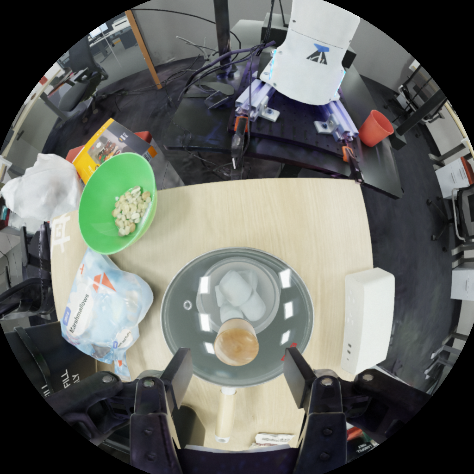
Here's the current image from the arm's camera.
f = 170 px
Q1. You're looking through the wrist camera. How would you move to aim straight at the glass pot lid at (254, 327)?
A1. Right: 0.6 inches; up: 0.1 inches

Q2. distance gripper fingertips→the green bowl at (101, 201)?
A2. 12.5 inches

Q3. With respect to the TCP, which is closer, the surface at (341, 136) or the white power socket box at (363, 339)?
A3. The white power socket box at (363, 339)

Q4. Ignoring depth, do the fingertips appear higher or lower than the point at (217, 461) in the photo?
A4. Higher

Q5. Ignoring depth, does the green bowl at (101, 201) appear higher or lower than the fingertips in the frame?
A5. Higher

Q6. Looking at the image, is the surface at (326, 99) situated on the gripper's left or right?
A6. Right

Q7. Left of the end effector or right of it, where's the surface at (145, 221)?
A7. Left

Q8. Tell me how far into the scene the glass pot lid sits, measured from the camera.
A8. 5.8 inches

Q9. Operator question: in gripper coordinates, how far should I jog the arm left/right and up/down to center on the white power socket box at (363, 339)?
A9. Right: 7.6 inches; down: 2.7 inches

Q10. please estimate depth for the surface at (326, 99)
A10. 9.6 inches

